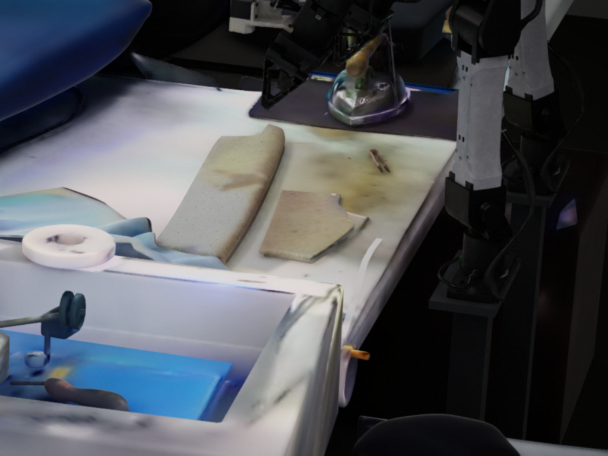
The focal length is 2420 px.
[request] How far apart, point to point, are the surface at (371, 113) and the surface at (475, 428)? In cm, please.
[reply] Around 110 cm, point to point.
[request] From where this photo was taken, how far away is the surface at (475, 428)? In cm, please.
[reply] It's roughly 322 cm from the lens.
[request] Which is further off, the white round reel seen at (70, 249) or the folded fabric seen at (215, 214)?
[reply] The folded fabric, it's more distant.
